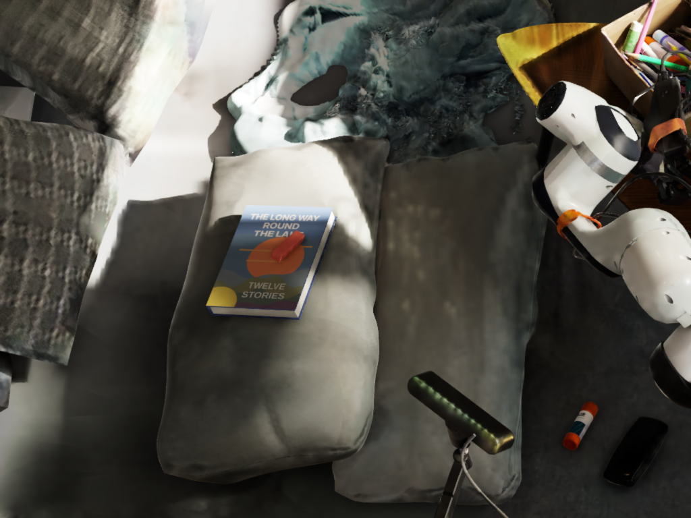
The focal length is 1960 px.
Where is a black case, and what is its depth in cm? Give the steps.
Pixel: (652, 435)
Edges: (620, 442), (651, 461)
Apparent span = sqrt((651 - 620)^2 + (461 - 442)^2) = 36 px
Real span ≈ 6.6 cm
Distance from the camera = focal length * real span / apparent span = 1960 * 6.6 / 36 = 359.3 cm
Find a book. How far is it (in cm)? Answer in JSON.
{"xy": [269, 291], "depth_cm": 349.2}
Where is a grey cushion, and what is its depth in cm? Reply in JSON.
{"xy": [260, 402], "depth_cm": 339.9}
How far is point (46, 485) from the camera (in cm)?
368.5
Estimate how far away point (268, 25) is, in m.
4.193
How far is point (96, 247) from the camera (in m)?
3.820
